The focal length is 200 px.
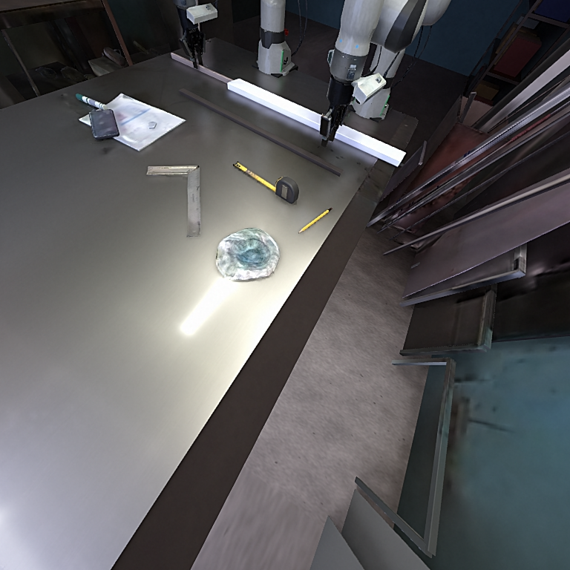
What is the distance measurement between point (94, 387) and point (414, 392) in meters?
1.503

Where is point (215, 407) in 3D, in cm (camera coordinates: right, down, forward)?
(-13.6, 23.9, 38.8)

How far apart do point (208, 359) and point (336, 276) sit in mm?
379

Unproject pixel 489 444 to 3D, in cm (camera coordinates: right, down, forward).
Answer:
(80.3, 62.5, 77.7)

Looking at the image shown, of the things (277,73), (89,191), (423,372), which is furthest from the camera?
(423,372)

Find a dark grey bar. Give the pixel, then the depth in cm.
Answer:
(320, 163), 74.1 cm

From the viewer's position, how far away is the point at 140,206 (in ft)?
1.901

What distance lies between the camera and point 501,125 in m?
1.261

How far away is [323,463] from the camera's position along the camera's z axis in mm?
1018

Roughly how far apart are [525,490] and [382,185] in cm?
110.5

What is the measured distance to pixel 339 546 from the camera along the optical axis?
31.98 inches

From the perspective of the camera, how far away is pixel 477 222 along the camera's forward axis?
1.226 meters

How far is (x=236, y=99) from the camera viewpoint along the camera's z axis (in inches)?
35.43

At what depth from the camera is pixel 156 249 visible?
20.65 inches

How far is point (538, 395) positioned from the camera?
2.370ft

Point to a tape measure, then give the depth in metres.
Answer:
(280, 189), 0.624 metres

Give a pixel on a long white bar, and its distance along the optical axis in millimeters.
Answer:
(286, 110), 861 millimeters

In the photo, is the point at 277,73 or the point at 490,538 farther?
the point at 277,73

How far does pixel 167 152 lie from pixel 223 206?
1.060 ft

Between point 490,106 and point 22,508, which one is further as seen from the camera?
point 490,106
